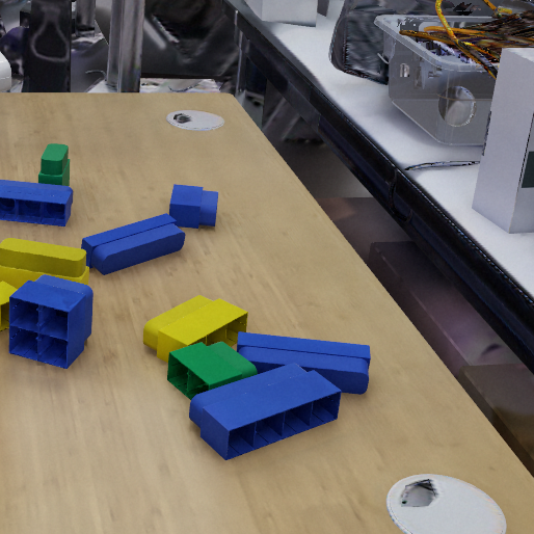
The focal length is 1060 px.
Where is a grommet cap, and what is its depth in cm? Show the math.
Pixel: (442, 519)
Endpoints: (390, 496), (502, 528)
Span in pixels = sqrt((502 - 390)^2 + (528 - 496)^2) = 116 px
Physical span: about 8.8 cm
Distance = focal length * physical span / span in pixels = 1060 * 8.8 / 116 = 80.4 cm
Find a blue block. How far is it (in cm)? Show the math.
Pixel: (250, 415)
Endpoints: (200, 431), (331, 383)
Span in pixels = sqrt((331 - 200)^2 + (431 - 383)^2) = 140 px
Physical span: about 13.0 cm
Distance = focal length * physical span / span in pixels = 1060 * 13.0 / 140 = 98.4 cm
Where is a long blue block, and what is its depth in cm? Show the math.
Pixel: (162, 242)
Endpoints: (128, 224), (140, 263)
Span in pixels = sqrt((140 - 128)^2 + (263 - 224)^2) = 41 px
Physical span: about 4.8 cm
Distance = focal length * physical span / span in pixels = 1060 * 4.8 / 41 = 124.1 cm
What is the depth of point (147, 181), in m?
1.448
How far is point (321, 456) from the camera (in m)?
0.908
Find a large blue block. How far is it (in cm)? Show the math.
Pixel: (42, 328)
Endpoints: (38, 361), (59, 278)
Span in pixels = sqrt((59 - 38)^2 + (361 - 278)^2) = 86 px
Physical span: about 8.3 cm
Distance = focal length * physical span / span in pixels = 1060 * 8.3 / 86 = 102.3 cm
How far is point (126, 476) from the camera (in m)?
0.867
